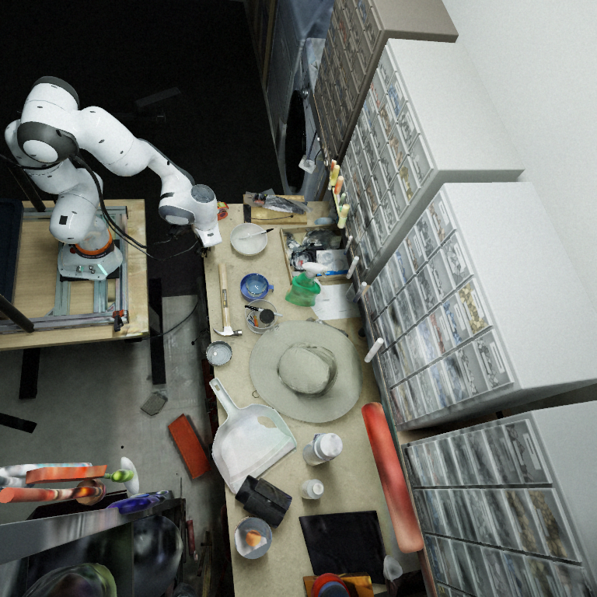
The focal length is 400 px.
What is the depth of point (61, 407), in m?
2.06
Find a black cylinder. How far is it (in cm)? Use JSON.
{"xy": [253, 498], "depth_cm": 113.9}
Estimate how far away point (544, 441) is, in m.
0.47
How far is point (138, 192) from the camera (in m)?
2.73
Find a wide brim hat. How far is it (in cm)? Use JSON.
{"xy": [308, 379], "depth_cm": 127.2}
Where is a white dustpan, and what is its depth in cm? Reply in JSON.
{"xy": [232, 442], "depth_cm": 127.7}
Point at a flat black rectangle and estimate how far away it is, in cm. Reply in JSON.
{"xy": [322, 533], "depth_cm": 120.0}
